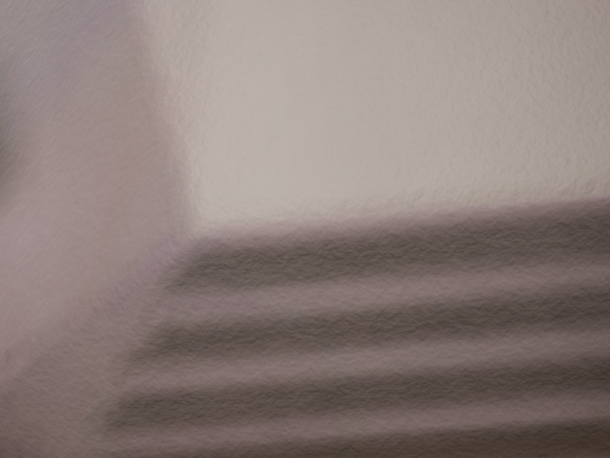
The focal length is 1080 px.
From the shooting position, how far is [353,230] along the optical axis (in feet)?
0.748

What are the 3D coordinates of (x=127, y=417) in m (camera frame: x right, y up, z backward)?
(-0.041, -0.044, -0.252)

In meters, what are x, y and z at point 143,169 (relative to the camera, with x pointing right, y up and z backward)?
(-0.036, 0.013, -0.244)

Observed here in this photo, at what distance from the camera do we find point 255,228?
0.229 meters

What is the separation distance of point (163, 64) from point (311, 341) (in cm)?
7.3

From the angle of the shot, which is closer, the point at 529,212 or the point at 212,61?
the point at 529,212

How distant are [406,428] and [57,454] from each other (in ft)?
0.274

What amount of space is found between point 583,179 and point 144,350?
10.3 cm

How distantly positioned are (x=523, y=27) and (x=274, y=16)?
0.057 meters

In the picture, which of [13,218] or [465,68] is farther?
[13,218]

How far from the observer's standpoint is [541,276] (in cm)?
23.4

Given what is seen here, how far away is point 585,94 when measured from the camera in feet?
0.773

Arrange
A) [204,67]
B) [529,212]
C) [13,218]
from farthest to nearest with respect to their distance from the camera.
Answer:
[13,218], [204,67], [529,212]

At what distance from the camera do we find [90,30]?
27.2 centimetres

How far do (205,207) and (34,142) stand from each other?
0.222 feet

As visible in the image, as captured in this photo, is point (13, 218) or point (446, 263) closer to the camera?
point (446, 263)

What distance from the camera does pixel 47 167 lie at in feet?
0.881

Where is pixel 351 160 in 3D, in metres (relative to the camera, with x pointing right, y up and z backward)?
(0.010, 0.015, -0.233)

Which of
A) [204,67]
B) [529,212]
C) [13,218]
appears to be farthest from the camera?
[13,218]

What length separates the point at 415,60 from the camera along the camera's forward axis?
244mm

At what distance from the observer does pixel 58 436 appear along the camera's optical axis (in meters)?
0.258

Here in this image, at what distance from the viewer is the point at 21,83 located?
28.7 cm

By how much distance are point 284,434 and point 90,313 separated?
0.175 feet
